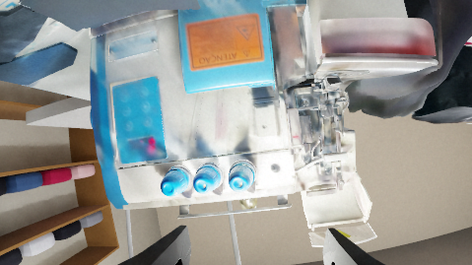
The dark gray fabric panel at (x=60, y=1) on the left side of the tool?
Yes
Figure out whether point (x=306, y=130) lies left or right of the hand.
Right
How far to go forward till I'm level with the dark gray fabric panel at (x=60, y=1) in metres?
0.109 meters
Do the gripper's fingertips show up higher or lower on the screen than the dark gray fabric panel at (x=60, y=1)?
Lower
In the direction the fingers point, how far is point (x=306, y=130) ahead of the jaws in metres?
0.155 meters
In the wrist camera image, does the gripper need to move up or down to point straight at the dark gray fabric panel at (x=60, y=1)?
Up
